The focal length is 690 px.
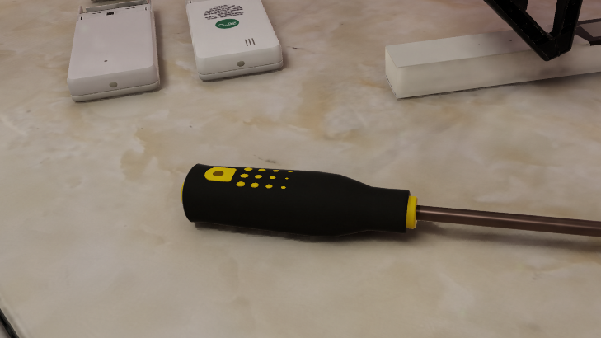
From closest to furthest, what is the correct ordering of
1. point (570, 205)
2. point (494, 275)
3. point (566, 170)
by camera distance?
1. point (494, 275)
2. point (570, 205)
3. point (566, 170)

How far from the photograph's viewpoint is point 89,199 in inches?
13.02

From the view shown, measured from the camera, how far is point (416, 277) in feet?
0.894

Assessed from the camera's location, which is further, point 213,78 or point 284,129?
point 213,78

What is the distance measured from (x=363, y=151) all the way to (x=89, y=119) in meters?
0.162

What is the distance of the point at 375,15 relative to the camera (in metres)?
0.488

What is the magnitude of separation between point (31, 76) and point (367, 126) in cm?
22.8

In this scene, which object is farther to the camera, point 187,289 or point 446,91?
point 446,91

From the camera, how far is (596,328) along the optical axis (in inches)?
9.65

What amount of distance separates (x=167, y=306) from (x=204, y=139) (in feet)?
0.397

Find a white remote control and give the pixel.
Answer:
(225, 33)

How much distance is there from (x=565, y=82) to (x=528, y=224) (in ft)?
0.496

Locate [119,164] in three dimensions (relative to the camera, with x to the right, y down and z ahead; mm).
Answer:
(-94, -2, 354)

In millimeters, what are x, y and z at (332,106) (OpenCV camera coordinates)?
(18, -35, 387)

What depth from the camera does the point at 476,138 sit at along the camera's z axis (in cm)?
35.1

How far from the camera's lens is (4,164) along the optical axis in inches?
14.25

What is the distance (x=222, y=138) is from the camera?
36.9 centimetres

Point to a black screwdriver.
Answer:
(248, 192)

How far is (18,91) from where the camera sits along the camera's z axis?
0.431m
